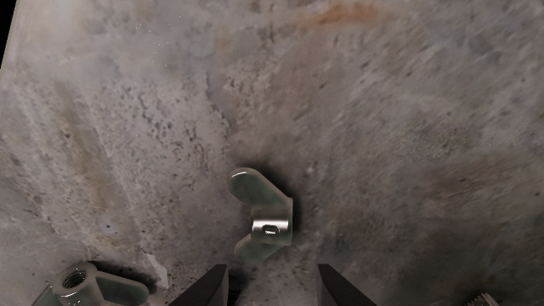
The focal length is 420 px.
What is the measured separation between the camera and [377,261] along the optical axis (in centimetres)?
19.8

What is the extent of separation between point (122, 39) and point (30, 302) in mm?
147

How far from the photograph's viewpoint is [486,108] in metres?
0.160

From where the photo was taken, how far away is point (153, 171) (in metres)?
0.174

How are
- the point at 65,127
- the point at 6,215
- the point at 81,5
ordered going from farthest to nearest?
the point at 6,215 → the point at 65,127 → the point at 81,5

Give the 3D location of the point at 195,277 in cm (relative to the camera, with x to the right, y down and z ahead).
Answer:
(-3.7, 5.9, 20.3)

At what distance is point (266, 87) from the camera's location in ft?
0.513

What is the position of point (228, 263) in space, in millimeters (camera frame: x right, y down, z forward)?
(-20, 51, 198)

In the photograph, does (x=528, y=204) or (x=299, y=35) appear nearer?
(x=299, y=35)

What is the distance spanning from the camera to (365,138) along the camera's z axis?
16.7 centimetres

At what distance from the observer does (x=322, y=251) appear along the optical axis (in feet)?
0.639

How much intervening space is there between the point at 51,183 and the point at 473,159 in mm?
173

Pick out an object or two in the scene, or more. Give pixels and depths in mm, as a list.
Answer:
- silver fastener (242,181): 159 mm

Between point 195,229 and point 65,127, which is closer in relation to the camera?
point 65,127

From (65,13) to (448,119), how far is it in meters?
0.143

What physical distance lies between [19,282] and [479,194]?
0.215 m

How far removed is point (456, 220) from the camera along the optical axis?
186mm

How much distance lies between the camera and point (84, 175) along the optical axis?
0.175 metres
